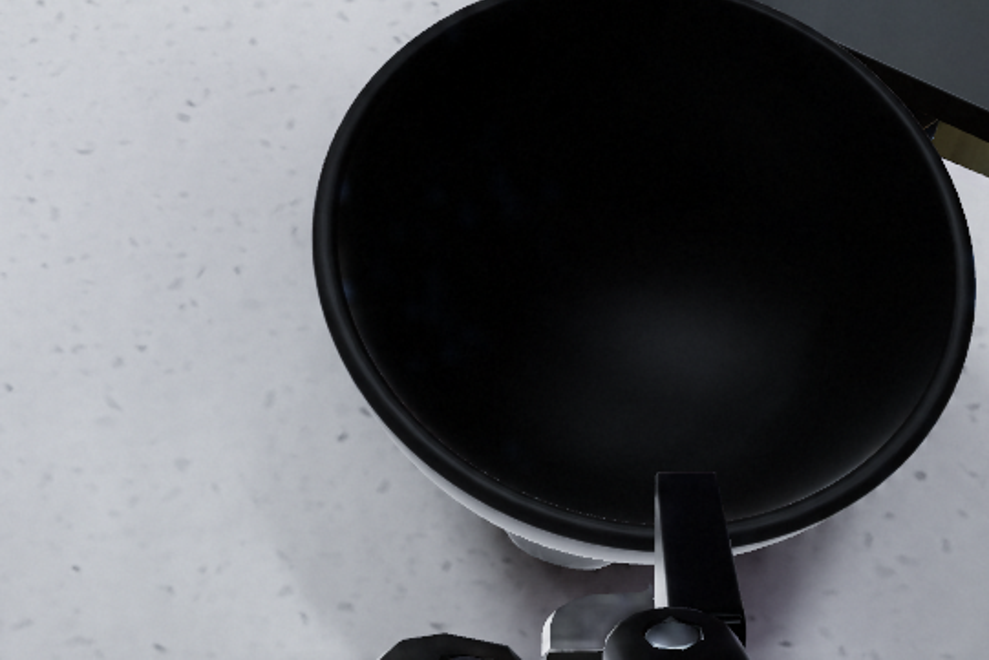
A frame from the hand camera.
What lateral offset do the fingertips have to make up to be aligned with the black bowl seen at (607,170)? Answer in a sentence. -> Compared with the fingertips, the black bowl seen at (607,170) sits off to the side by 3.1 cm left.
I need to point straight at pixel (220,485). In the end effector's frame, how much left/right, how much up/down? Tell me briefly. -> The gripper should go 11.0 cm left and 4.0 cm down.
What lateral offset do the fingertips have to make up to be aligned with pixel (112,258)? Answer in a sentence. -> Compared with the fingertips, pixel (112,258) sits off to the side by 14.0 cm left.
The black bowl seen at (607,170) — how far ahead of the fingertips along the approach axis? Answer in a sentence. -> Along the gripper's pointing direction, the black bowl seen at (607,170) lies ahead of the fingertips by 15.0 cm.
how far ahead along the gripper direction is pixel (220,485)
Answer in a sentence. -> For the fingertips to be even with pixel (220,485), the arm must advance 10.9 cm.
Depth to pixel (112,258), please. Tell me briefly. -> The distance between the lens and pixel (112,258) is 30.9 cm.
